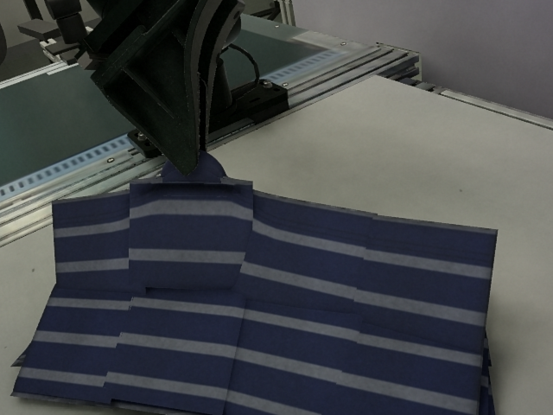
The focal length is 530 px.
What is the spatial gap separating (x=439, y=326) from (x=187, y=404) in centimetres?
15.8

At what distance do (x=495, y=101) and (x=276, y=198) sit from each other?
0.446 m

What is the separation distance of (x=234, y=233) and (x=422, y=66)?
510 millimetres

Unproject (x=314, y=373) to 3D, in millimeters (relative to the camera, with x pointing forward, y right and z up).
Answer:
(313, 23, -99)

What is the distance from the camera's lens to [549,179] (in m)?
0.462

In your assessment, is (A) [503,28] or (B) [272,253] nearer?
(B) [272,253]

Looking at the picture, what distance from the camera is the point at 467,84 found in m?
0.699

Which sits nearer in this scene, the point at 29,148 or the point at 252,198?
the point at 252,198

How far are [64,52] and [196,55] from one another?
0.899 m

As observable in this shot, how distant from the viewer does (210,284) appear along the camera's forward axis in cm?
35.9

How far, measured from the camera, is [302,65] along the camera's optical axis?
78.1 centimetres

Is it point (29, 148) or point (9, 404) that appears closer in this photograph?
point (9, 404)

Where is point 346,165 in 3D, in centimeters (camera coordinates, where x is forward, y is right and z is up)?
(53.9, 7.2, 4.3)

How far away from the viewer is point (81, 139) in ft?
2.309

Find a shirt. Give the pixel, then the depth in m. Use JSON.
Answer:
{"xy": [259, 287], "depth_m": 0.349}

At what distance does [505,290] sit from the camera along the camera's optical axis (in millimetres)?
369

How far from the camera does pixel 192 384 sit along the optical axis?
326mm

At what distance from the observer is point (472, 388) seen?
288 millimetres
